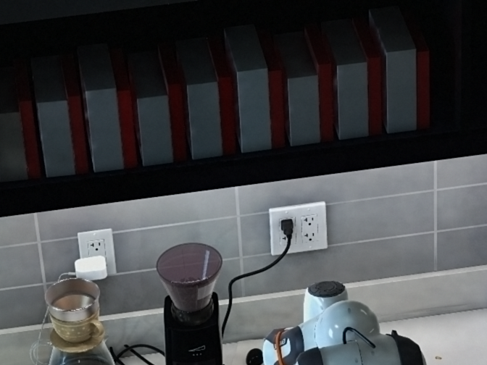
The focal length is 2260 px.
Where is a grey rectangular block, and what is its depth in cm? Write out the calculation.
Location: (144, 86)
Edge pixels: (145, 51), (156, 164)
Apparent size = sqrt((156 - 145)**2 + (164 - 51)**2) = 114 px
Actual size ~ 21.2 cm
Depth = focal length * actual size / apparent size = 2260 * 21.2 / 114 = 420.3 cm
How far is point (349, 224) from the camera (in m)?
4.607
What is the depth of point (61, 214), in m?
4.489
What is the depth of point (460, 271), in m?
4.707
